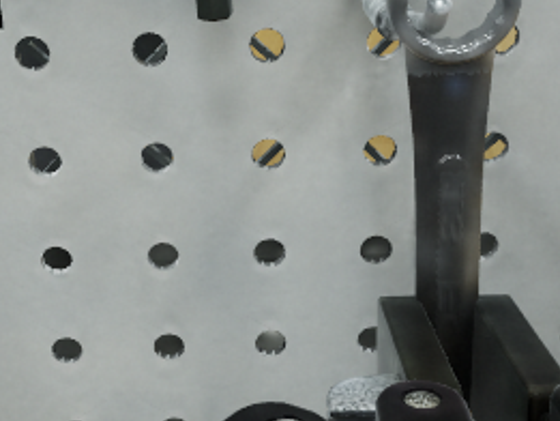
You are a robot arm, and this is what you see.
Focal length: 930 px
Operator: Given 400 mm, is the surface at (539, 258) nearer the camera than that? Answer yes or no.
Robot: Yes.
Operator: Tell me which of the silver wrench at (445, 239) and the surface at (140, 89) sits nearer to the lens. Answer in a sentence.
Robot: The silver wrench at (445, 239) is in front.
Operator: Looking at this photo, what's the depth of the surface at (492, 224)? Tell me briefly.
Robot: Roughly 221 mm from the viewpoint.
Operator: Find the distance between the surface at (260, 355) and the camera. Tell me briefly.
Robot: About 234 mm from the camera.
